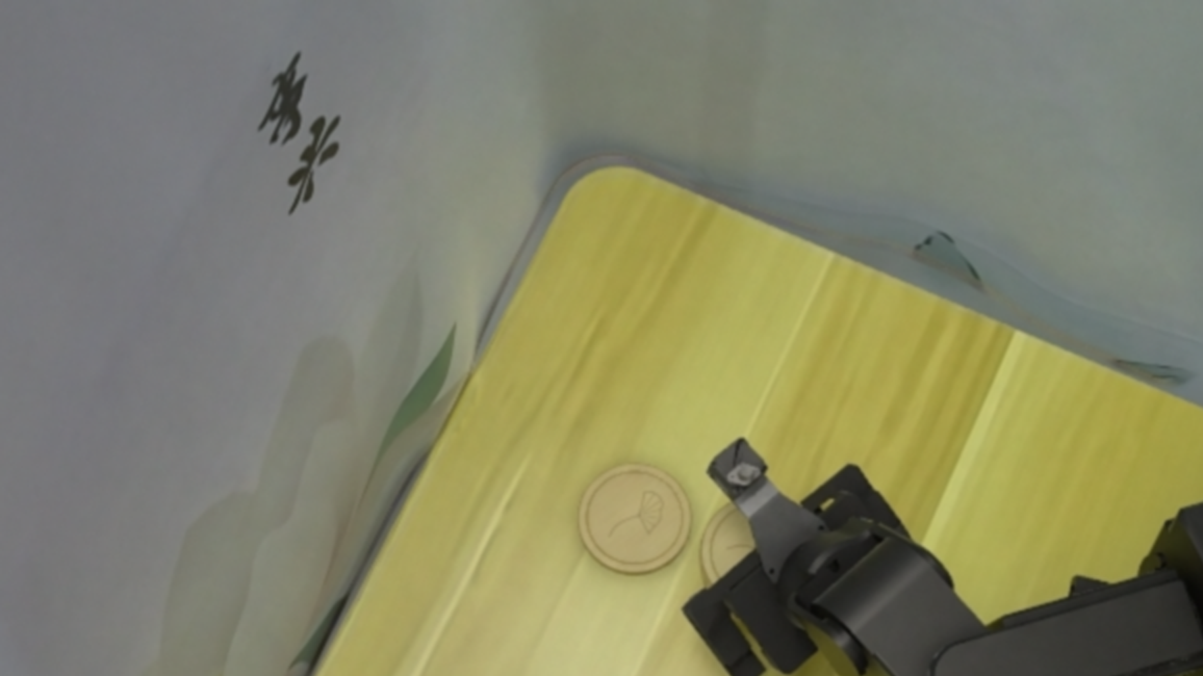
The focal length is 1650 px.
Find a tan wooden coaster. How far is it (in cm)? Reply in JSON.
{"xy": [620, 538], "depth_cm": 110.5}
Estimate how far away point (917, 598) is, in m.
0.891
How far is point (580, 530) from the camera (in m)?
1.106
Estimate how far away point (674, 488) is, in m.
1.111
